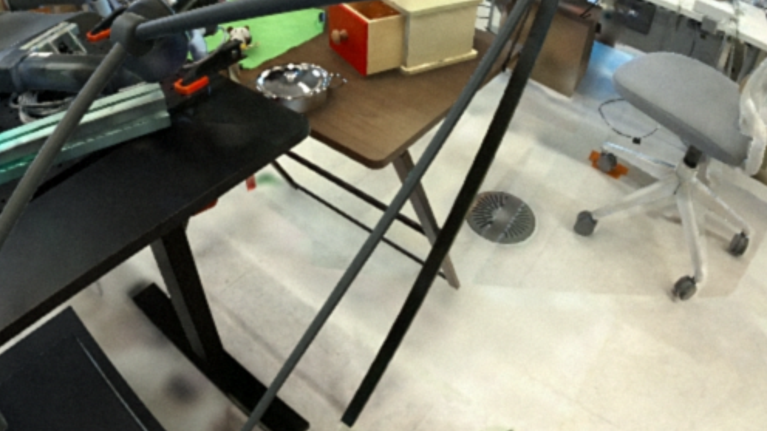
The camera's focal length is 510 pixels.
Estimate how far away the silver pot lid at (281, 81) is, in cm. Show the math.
Actual size ≈ 9.7 cm
Opposite edges: (255, 81), (324, 81)
Apparent size = 324 − 255 = 69 px
Depth = focal length × actual size / apparent size = 510 × 9.7 / 69 = 71.7 cm
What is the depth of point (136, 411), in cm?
89.4
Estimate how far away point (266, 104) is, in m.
0.605
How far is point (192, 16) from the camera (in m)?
0.345
